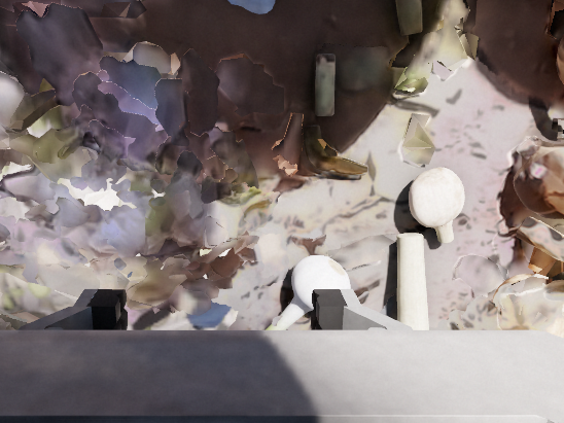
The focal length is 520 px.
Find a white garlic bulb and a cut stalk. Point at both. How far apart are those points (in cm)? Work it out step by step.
White garlic bulb: pixel (427, 204), depth ≈ 39.1 cm
Cut stalk: pixel (324, 93), depth ≈ 38.0 cm
Offset in the image plane ≈ 11.3 cm
Depth offset = 39.1 - 38.0 = 1.1 cm
Straight-line distance = √(offset in the image plane² + depth offset²) = √(11.3² + 1.1²) = 11.4 cm
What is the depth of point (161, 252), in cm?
39.4
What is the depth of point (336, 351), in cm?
13.1
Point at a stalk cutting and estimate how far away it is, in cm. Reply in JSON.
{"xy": [412, 26], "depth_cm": 36.7}
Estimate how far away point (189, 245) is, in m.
0.397
